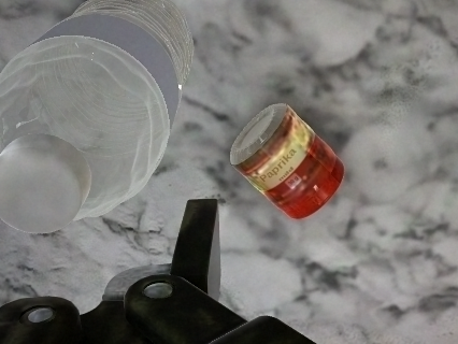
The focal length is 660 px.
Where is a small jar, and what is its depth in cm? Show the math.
Location: (268, 162)
Edges: (253, 185), (310, 129)
Apparent size = √((310 − 253)² + (185 − 129)²) = 80 px
Real size ≈ 4.4 cm
Depth = focal length × real size ÷ apparent size = 660 × 4.4 ÷ 80 = 36.3 cm
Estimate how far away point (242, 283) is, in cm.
42.8
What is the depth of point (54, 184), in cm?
18.2
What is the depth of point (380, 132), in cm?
39.1
